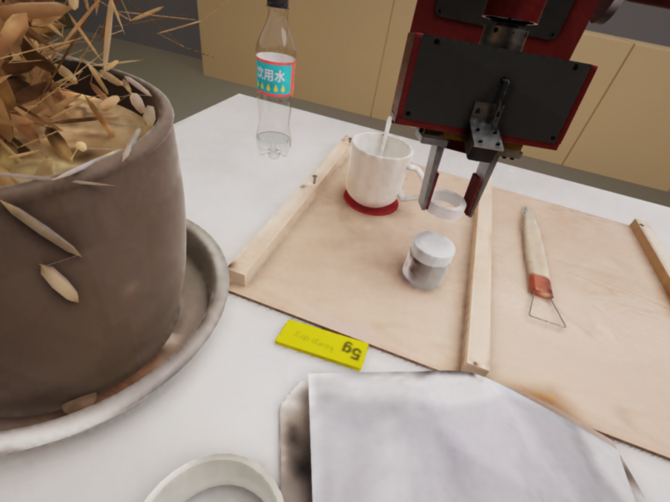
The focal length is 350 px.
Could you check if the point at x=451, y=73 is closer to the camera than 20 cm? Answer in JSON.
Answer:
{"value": false}
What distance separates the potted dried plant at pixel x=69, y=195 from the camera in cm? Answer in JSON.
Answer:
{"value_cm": 16.8}
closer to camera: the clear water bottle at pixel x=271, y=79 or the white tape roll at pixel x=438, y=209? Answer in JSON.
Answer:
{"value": "white tape roll"}
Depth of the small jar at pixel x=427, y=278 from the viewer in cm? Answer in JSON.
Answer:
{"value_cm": 40.7}
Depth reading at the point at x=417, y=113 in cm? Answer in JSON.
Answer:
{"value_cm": 32.5}
